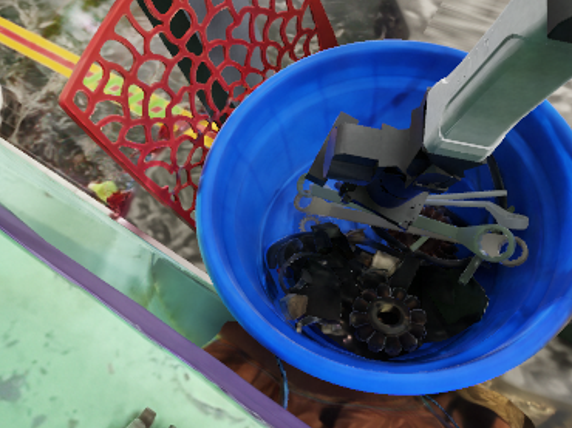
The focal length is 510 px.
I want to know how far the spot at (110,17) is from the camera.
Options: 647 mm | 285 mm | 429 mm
647 mm
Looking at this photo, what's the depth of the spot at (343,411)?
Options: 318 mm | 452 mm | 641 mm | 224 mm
641 mm
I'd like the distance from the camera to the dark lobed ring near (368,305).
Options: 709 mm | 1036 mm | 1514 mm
709 mm
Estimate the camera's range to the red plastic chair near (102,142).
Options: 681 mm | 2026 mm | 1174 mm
681 mm
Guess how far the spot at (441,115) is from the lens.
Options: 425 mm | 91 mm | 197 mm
425 mm
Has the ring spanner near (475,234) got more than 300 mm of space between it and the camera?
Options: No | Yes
Yes
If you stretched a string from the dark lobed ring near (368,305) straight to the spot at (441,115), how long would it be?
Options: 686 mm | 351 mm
351 mm
